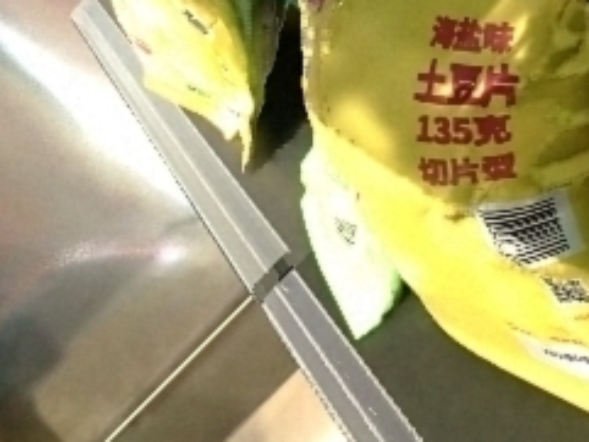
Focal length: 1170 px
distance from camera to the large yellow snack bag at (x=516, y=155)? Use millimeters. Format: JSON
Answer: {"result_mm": 434}
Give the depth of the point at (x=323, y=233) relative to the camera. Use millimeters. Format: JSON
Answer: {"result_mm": 726}
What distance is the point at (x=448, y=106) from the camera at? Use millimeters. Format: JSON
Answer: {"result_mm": 439}
